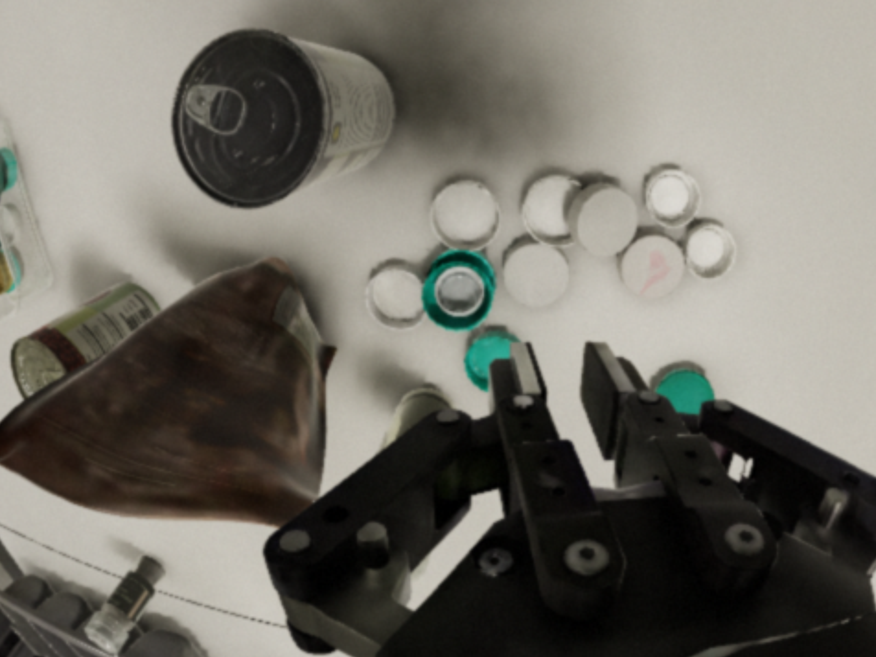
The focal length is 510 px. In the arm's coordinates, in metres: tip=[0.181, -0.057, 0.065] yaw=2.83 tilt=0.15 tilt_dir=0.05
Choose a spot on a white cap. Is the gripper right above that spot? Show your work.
White cap: pixel (472, 214)
Going straight down, the gripper lands at: (547, 260)
Error right in the picture ≈ -0.044 m
Error up in the picture ≈ 0.023 m
Picture right, in the arm's axes = (cos(yaw), sin(yaw)) = (cos(2.83), sin(2.83)) = (-0.952, 0.307)
Picture up, in the arm's axes = (-sin(yaw), cos(yaw)) = (-0.307, -0.952)
Move = error right * picture right + error up * picture up = -0.044 * (-0.952, 0.307) + 0.023 * (-0.307, -0.952) = (0.035, -0.035) m
Target = tip + move = (0.181, -0.057) + (0.035, -0.035) = (0.216, -0.092) m
Distance to move = sqrt(0.035^2 + (-0.035)^2) = 0.049 m
Lined up (within 0.02 m)? 0.049 >= 0.02, so no
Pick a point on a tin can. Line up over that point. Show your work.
Tin can: pixel (227, 127)
Going straight down, the gripper lands at: (547, 260)
Error right in the picture ≈ -0.134 m
Error up in the picture ≈ 0.083 m
Picture right, in the arm's axes = (cos(yaw), sin(yaw)) = (cos(2.83), sin(2.83)) = (-0.952, 0.307)
Picture up, in the arm's axes = (-sin(yaw), cos(yaw)) = (-0.307, -0.952)
Move = error right * picture right + error up * picture up = -0.134 * (-0.952, 0.307) + 0.083 * (-0.307, -0.952) = (0.102, -0.120) m
Target = tip + move = (0.181, -0.057) + (0.102, -0.120) = (0.283, -0.177) m
Distance to move = sqrt(0.102^2 + (-0.120)^2) = 0.157 m
Lined up before the move (within 0.02 m)? 0.157 >= 0.02, so no
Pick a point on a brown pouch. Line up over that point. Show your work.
Brown pouch: pixel (210, 363)
Going straight down, the gripper lands at: (547, 260)
Error right in the picture ≈ -0.171 m
Error up in the picture ≈ -0.033 m
Picture right, in the arm's axes = (cos(yaw), sin(yaw)) = (cos(2.83), sin(2.83)) = (-0.952, 0.307)
Picture up, in the arm's axes = (-sin(yaw), cos(yaw)) = (-0.307, -0.952)
Move = error right * picture right + error up * picture up = -0.171 * (-0.952, 0.307) + (-0.033) * (-0.307, -0.952) = (0.173, -0.021) m
Target = tip + move = (0.181, -0.057) + (0.173, -0.021) = (0.354, -0.078) m
Distance to move = sqrt(0.173^2 + (-0.021)^2) = 0.174 m
Lined up before the move (within 0.02 m)? 0.174 >= 0.02, so no
